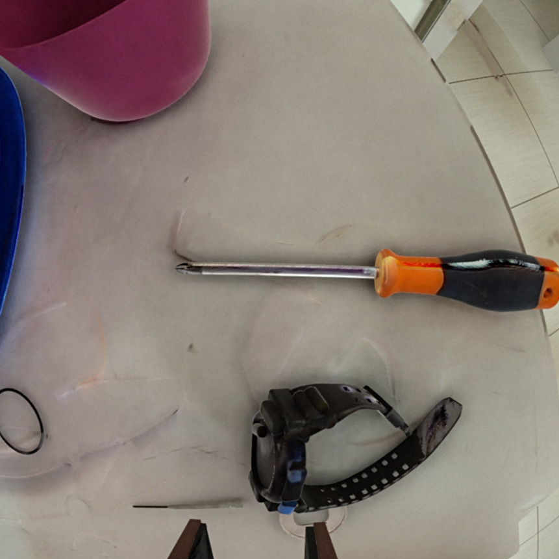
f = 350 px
how far the black sport watch at [316, 404] from the pink plastic cup at [111, 29] -> 164mm
how far point [95, 204] from point [265, 202] -> 94mm
how far point [469, 276] from point [273, 334] -> 102mm
how far point [271, 385] from point [91, 213] -> 136mm
